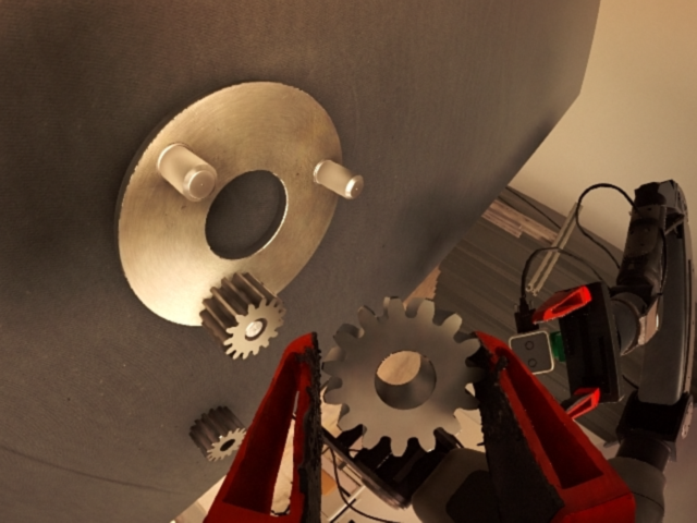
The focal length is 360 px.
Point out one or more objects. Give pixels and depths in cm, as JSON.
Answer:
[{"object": "planetary gear", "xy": [445, 373], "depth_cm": 8.4}, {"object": "silver carrier plate", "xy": [150, 189], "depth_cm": 12.7}]

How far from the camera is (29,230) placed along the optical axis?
0.321 ft

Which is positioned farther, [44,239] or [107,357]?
[107,357]

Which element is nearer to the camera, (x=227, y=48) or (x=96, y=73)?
(x=96, y=73)

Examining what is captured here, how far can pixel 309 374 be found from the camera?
0.08 m

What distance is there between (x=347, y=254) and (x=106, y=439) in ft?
0.75

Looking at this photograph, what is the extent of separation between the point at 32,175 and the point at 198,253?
0.288 feet

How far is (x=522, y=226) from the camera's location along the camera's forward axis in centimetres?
119.2

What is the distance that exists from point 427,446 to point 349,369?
29mm

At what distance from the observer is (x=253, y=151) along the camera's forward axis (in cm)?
15.7

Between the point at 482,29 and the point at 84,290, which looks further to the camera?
the point at 482,29

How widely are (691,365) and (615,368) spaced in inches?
13.54

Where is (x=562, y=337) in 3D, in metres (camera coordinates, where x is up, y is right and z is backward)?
(-0.069, 0.194, -0.280)

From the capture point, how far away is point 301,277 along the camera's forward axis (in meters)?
0.26

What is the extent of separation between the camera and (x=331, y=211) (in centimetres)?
22.8

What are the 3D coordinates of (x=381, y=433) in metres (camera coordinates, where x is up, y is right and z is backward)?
(-0.044, 0.008, -0.084)

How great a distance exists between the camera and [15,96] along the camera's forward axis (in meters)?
0.07

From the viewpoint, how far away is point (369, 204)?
0.898ft
